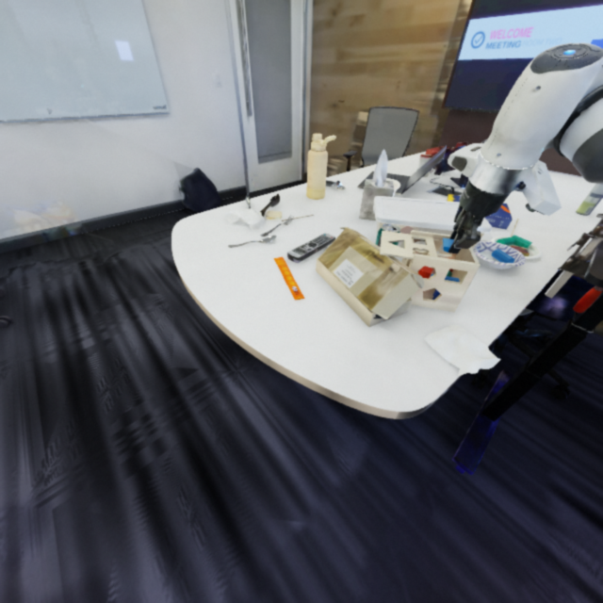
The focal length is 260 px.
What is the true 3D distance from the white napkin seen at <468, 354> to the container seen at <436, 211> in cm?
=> about 50.9 cm
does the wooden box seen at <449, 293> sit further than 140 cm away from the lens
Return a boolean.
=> false
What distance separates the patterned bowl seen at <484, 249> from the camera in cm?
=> about 87.4 cm
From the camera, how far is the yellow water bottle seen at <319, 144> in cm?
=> about 109.9 cm
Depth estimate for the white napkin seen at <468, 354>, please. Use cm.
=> about 53.4 cm
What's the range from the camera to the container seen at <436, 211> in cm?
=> about 83.4 cm
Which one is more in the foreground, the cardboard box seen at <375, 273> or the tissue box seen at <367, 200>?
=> the cardboard box
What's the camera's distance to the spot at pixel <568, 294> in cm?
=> about 111.3 cm
